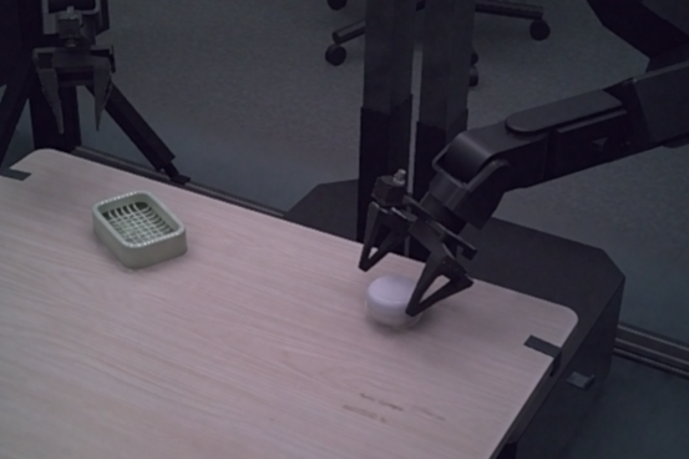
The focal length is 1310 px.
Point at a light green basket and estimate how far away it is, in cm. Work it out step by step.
Pixel: (106, 235)
Opposite edges: (100, 241), (176, 216)
Size in pixels = √((176 − 100)² + (241 − 216)²) = 80 px
Actual size ≈ 10.1 cm
Depth = focal length × actual size ÷ size in pixels = 1310 × 10.1 ÷ 80 = 165.4 cm
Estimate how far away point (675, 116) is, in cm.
151.4
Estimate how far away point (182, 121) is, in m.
3.218
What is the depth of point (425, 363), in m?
1.444
